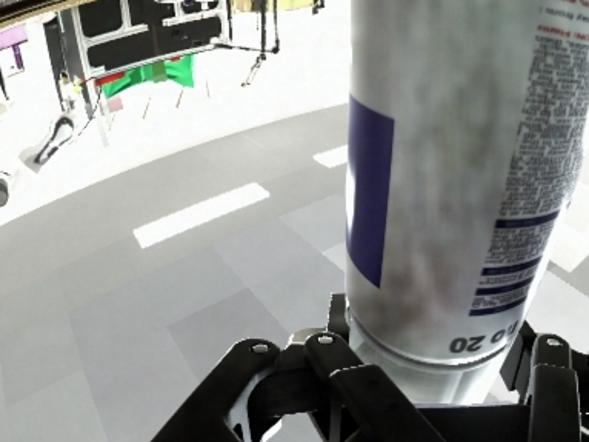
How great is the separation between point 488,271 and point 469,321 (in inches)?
0.63

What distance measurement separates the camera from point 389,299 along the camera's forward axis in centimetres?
10.2

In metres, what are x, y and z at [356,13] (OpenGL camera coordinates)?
(0.012, 0.043, -0.080)

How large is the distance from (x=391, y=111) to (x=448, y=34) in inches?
0.77

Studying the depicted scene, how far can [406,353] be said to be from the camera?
0.356 feet

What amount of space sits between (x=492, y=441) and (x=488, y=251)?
0.134ft

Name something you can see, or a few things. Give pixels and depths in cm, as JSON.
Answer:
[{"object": "white spray can", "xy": [452, 162], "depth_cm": 7.5}]

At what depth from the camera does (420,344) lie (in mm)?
103

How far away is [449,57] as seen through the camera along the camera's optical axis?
6.5 cm

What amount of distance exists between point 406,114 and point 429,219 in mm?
22

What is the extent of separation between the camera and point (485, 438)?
0.246 ft

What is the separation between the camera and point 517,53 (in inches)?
2.36

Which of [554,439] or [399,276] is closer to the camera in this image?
[554,439]

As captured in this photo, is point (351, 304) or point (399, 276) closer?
point (399, 276)

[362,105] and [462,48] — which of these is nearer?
[462,48]

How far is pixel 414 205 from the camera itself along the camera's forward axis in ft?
0.276

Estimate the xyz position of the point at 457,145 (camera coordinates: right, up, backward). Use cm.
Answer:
(2.9, 1.4, -7.3)

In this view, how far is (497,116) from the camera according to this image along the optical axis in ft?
0.219
